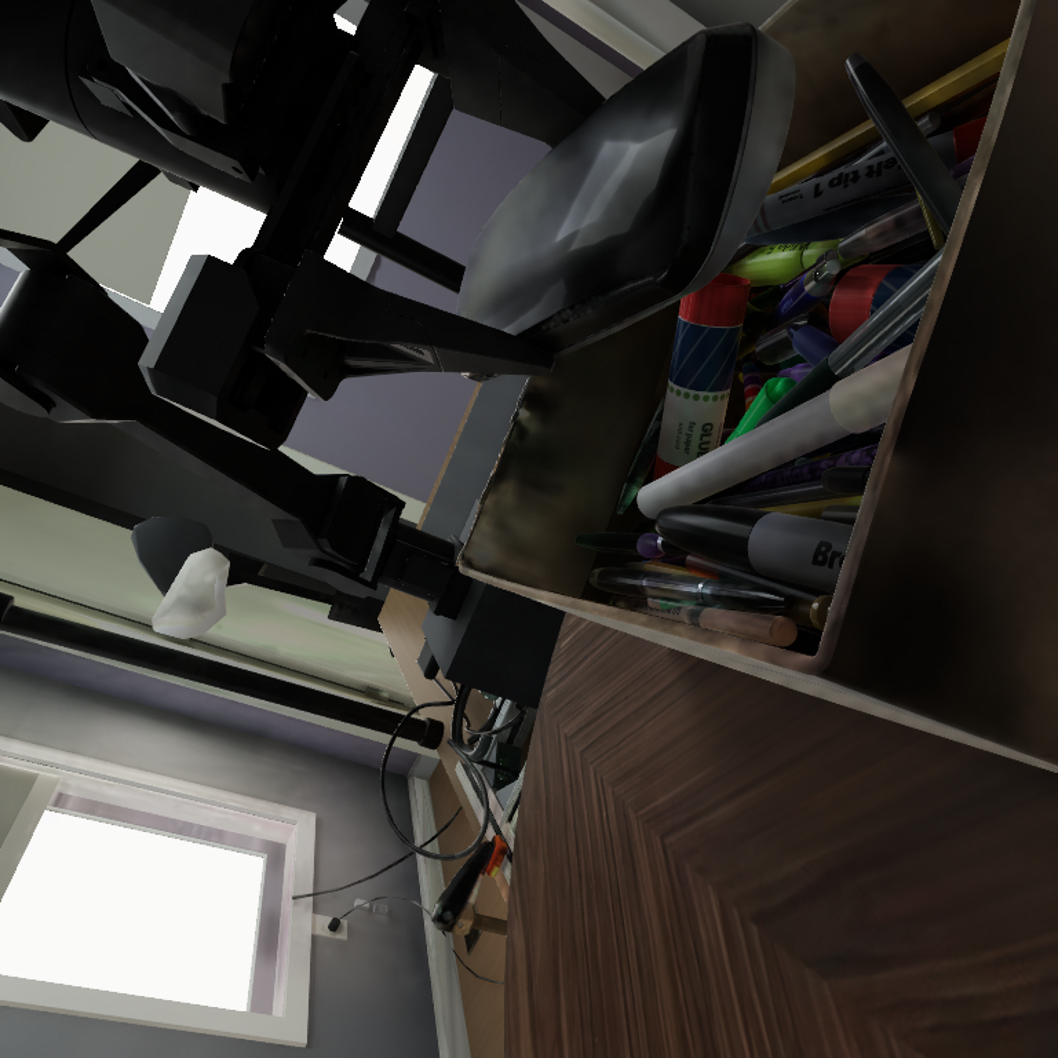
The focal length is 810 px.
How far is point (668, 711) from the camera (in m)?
0.360
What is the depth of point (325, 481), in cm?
63.8
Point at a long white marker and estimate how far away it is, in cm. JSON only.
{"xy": [715, 473], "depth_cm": 28.0}
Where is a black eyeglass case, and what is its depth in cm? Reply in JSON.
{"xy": [672, 141], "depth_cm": 17.1}
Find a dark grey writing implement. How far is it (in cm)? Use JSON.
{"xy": [896, 121], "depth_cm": 22.2}
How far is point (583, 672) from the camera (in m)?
0.448
